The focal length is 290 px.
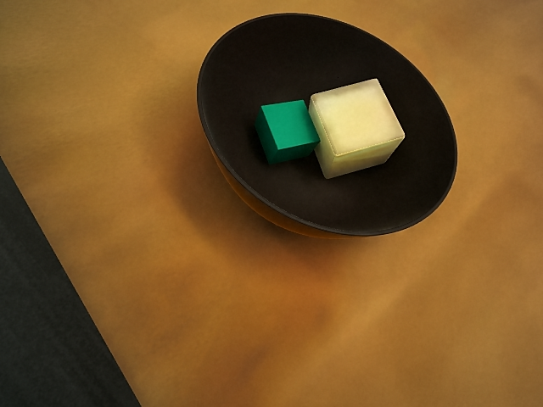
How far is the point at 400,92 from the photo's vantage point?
0.753ft

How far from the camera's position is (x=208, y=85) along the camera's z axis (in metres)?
0.180

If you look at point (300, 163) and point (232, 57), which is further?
point (300, 163)

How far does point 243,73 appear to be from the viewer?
0.218 metres

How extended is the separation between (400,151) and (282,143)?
0.323ft

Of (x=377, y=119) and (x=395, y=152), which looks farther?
(x=395, y=152)

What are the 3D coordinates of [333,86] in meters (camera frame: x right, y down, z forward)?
(0.053, -0.102, 0.251)

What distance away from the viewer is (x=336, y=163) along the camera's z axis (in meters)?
0.207

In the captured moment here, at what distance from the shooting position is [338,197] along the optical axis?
22.9 cm

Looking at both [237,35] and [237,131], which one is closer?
[237,35]

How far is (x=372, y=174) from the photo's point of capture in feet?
0.785

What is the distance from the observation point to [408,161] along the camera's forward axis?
0.222 m

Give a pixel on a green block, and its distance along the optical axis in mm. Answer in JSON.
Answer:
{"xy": [282, 131], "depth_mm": 210}

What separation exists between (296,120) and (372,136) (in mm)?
56

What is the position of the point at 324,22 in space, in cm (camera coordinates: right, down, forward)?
(4.0, -13.6, 21.7)

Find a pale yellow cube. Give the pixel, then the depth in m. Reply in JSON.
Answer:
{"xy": [355, 136], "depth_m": 0.199}

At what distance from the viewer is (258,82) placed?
9.14 inches

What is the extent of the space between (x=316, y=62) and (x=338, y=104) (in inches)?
2.29

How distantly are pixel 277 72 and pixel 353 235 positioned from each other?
15.7 cm
